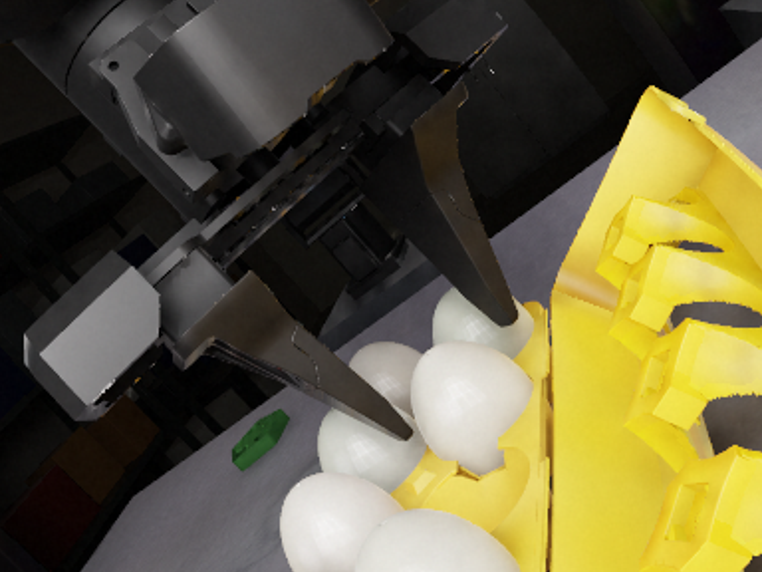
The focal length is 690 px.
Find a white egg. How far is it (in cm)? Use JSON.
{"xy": [449, 406], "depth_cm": 21.0}
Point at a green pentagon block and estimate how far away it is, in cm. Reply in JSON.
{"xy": [253, 447], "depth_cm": 48.0}
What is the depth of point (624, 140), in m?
0.229
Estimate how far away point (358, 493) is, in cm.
20.6
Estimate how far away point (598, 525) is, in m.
0.157
